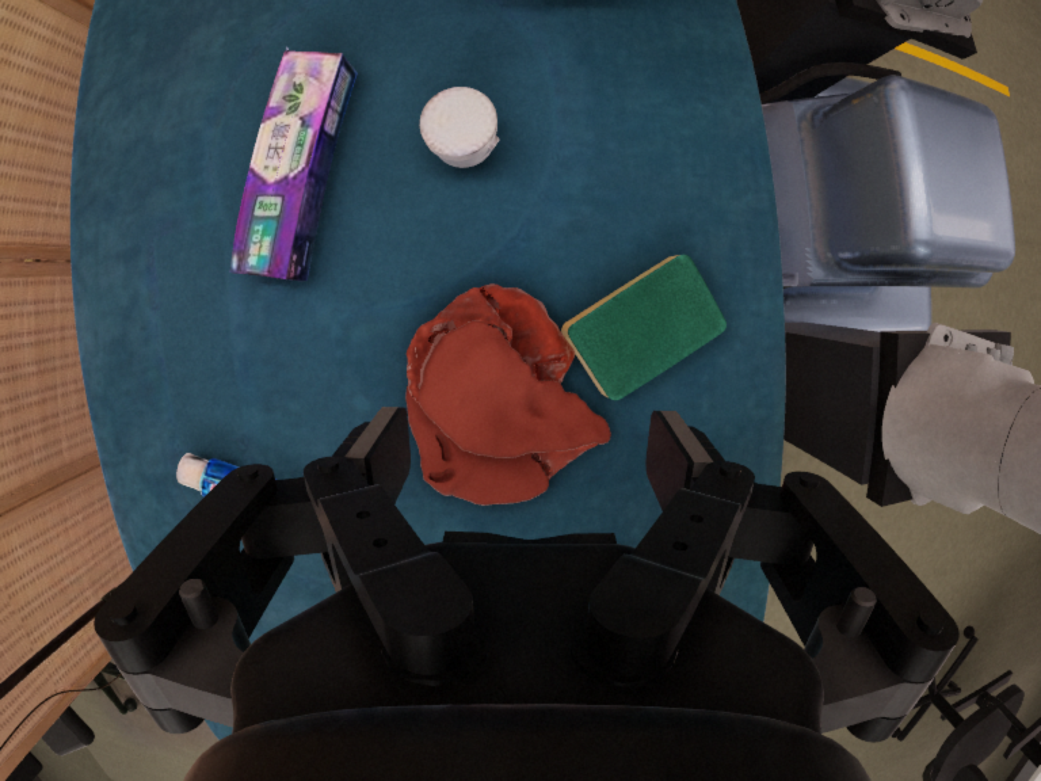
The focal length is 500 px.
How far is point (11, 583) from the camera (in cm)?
60.1
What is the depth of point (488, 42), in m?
0.345
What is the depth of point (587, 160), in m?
0.365
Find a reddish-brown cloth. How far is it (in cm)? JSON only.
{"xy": [487, 374], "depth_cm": 35.0}
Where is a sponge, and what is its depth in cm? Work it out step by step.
Pixel: (666, 292)
Edges: (621, 287), (671, 366)
Size in the image = √((671 - 621)² + (366 - 287)²) = 93 px
True size ≈ 7.0 cm
Depth = focal length × true size / size in the image = 500 × 7.0 / 93 = 37.6 cm
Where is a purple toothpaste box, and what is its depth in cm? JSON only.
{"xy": [325, 95], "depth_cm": 31.4}
